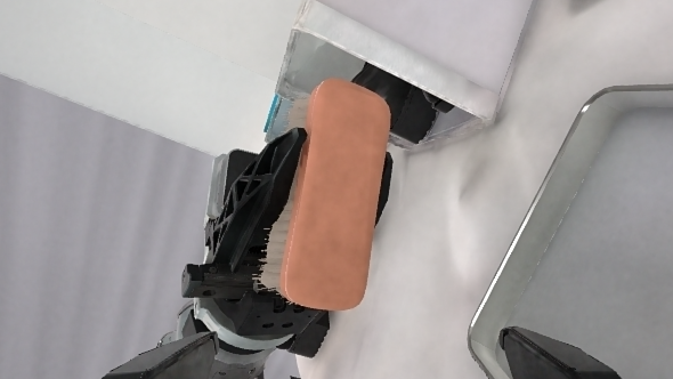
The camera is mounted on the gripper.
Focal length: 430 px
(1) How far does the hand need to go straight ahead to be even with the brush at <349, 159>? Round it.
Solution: Roughly 3 in.
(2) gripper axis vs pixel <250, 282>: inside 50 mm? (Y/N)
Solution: N
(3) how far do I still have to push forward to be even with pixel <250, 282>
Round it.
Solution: Pixel <250, 282>: 4 in.
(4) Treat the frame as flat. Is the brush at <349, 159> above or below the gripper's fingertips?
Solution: The brush at <349, 159> appears above the gripper's fingertips in the frame.
